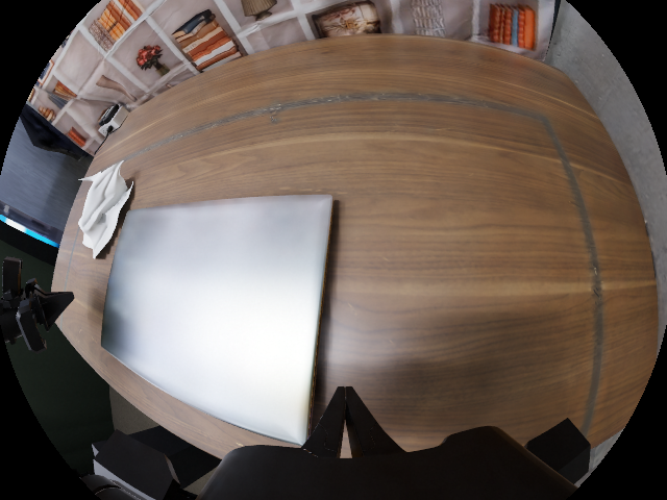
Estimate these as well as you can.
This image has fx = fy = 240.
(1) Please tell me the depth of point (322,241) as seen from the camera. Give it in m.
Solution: 0.206 m
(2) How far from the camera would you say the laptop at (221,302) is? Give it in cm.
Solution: 20.4 cm
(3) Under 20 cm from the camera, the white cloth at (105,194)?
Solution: No
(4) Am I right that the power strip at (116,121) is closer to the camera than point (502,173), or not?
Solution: No
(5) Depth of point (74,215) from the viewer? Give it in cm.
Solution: 40.8 cm
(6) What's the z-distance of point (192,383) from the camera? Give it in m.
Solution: 0.183 m
